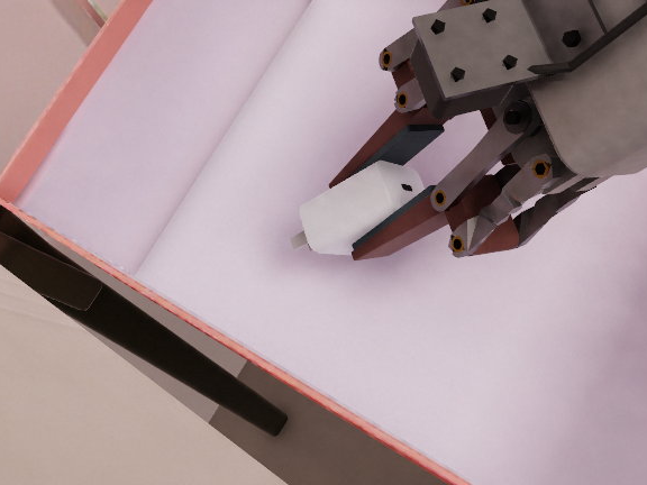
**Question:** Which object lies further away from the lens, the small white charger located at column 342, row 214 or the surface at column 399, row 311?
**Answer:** the surface at column 399, row 311

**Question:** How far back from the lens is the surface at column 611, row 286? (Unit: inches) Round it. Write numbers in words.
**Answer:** thirteen inches

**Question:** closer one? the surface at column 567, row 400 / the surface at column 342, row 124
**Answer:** the surface at column 567, row 400

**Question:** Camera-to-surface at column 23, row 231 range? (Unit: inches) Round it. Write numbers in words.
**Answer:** fifteen inches

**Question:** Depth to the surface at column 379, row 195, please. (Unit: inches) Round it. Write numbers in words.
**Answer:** twelve inches

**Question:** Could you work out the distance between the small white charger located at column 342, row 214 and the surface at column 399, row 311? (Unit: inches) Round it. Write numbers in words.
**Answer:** three inches

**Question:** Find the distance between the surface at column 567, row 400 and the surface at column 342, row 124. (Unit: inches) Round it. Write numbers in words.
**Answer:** seven inches

